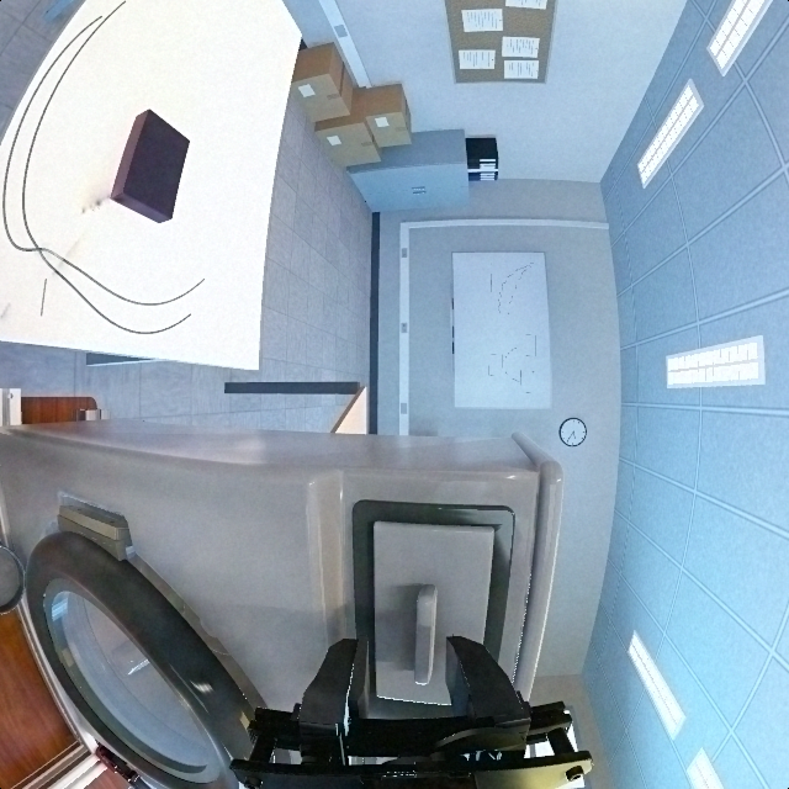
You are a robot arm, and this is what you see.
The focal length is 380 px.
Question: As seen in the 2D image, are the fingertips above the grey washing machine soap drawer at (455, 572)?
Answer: no

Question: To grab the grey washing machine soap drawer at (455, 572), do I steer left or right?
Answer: right

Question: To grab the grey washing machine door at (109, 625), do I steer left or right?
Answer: left

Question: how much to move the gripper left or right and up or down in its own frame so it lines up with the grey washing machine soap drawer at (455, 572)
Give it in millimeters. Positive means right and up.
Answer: (20, 29)

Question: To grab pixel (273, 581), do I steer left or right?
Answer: left

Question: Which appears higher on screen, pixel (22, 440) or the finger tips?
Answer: pixel (22, 440)

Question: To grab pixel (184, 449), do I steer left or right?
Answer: left

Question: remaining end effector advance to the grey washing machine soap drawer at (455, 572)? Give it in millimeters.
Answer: 20

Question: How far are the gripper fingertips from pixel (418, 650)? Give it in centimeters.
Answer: 1.1

